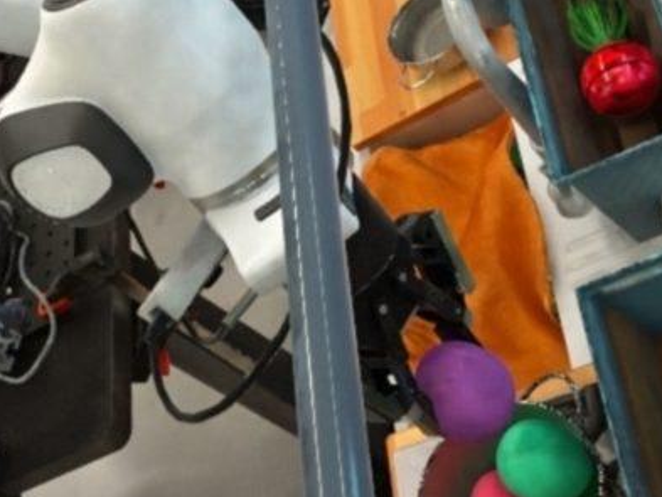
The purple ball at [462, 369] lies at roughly 71.1 centimeters from the camera.
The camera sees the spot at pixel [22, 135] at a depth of 61.5 centimeters.
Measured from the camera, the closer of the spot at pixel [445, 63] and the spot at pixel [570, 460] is the spot at pixel [570, 460].
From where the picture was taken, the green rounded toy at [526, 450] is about 77.8 centimeters away.
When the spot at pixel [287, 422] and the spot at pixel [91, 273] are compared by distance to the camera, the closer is the spot at pixel [91, 273].
